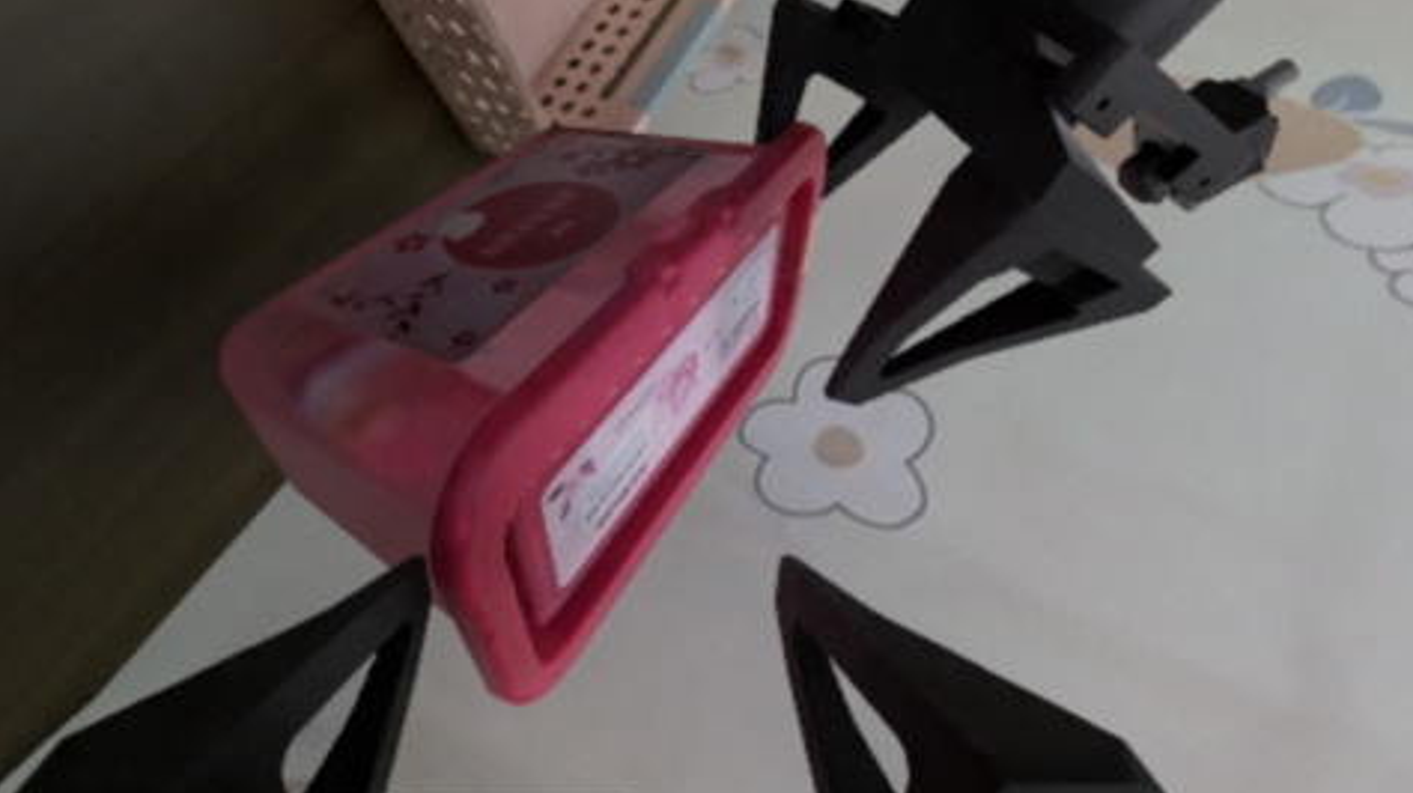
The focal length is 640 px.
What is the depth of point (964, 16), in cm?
14.3
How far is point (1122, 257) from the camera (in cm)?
13.8
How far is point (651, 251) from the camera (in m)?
0.147
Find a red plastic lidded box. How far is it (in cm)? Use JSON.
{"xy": [523, 418], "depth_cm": 11.4}
